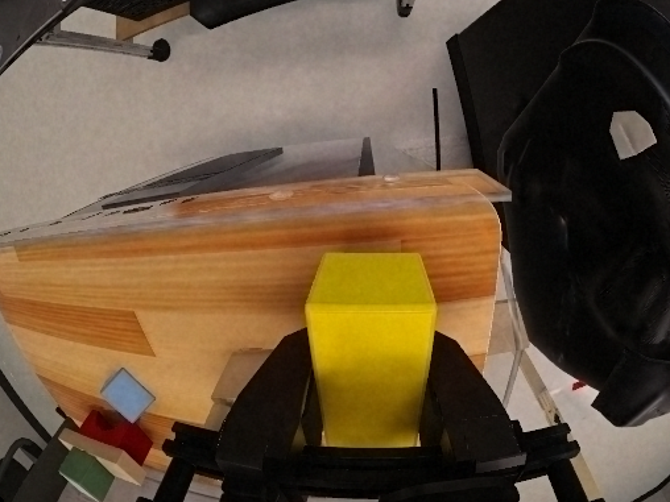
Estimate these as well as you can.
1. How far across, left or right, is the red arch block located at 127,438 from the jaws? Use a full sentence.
For the fingers to line up with the red arch block located at 127,438, the hand should shift 17.8 cm to the left.
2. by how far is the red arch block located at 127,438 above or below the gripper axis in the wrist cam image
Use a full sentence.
In the eye-in-hand camera, the up/down gap between the gripper's aim and the red arch block located at 127,438 is 12.3 cm down.
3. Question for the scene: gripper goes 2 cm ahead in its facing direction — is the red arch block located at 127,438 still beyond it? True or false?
false
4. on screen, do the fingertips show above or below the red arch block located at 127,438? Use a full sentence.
The fingertips appear above the red arch block located at 127,438 in the photo.
